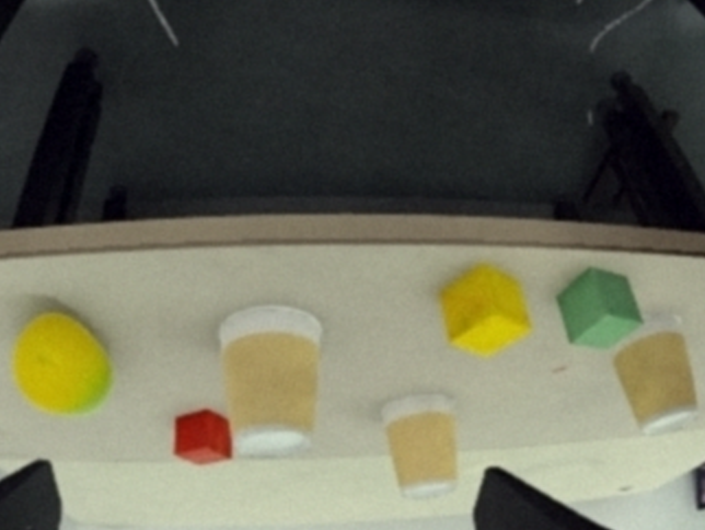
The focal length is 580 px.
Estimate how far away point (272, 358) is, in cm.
35.6
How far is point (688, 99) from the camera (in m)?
1.06
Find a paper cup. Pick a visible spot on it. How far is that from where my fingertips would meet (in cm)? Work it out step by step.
Where the fingertips would meet: at (267, 492), depth ≈ 11.4 cm
Paper cup: at (285, 366), depth ≈ 35.6 cm
Forward = object depth - fingertip depth = 35.6 - 11.4 = 24.2 cm
Right of the fingertips ≈ -0.3 cm
Down from the fingertips ≈ -1.9 cm
Straight-line distance = √(forward² + right² + down²) = √(24.2² + (-0.3)² + (-1.9)²) = 24.3 cm
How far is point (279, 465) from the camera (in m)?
0.68
